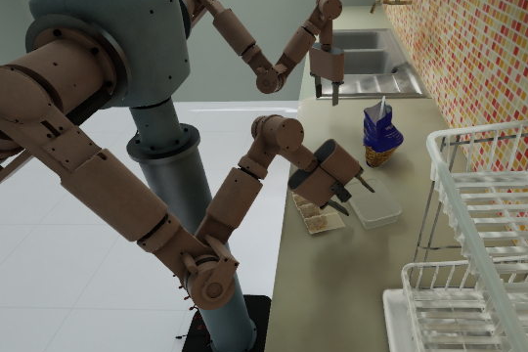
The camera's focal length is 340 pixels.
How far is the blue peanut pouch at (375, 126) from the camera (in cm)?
107.6
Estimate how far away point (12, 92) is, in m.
0.402
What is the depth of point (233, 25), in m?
1.009
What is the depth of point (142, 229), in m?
0.473
